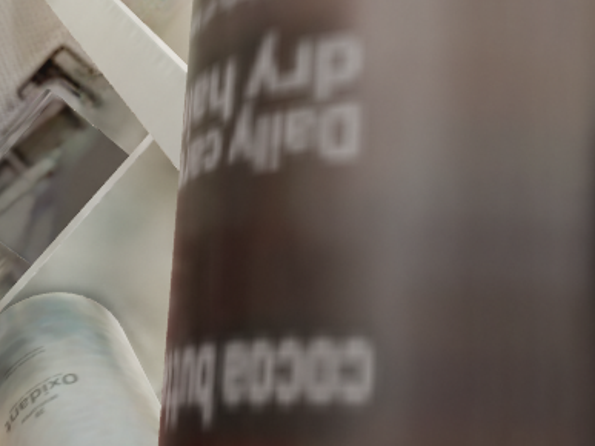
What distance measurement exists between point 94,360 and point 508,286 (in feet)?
1.975

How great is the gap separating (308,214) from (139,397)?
0.572m

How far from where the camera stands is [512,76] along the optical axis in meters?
0.080

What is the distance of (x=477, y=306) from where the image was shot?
77 millimetres

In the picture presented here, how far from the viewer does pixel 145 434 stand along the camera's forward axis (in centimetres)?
60.1

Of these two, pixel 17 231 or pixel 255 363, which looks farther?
pixel 17 231

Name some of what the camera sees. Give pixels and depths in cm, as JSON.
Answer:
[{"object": "white developer bottle", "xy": [89, 432], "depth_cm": 59.5}]

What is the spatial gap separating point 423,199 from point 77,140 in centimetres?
98.9

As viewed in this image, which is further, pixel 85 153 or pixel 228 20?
pixel 85 153

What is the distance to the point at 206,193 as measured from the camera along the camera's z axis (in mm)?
89

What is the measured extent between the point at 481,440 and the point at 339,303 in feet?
0.040

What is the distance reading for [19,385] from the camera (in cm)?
65.9

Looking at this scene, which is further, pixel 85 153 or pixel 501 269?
pixel 85 153

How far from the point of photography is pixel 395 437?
0.248 feet

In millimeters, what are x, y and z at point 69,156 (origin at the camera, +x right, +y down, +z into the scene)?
(-186, -55, 1049)

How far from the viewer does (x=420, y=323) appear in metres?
0.077

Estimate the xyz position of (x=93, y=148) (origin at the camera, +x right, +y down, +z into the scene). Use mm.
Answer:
(-168, -62, 1053)

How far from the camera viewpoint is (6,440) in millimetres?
636
